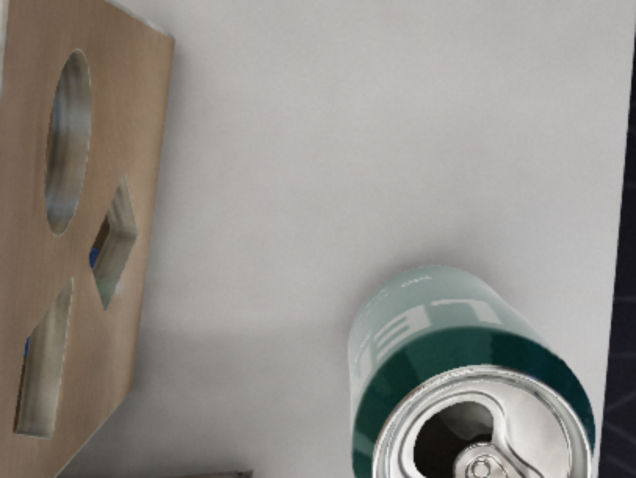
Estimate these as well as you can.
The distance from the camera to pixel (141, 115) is 26.2 centimetres.
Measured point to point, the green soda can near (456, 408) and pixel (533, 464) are 2.4 centimetres apart.
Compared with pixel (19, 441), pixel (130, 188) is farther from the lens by 6.6 centimetres.
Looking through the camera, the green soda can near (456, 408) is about 19.5 centimetres away.
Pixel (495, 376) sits 18.5 centimetres from the camera.
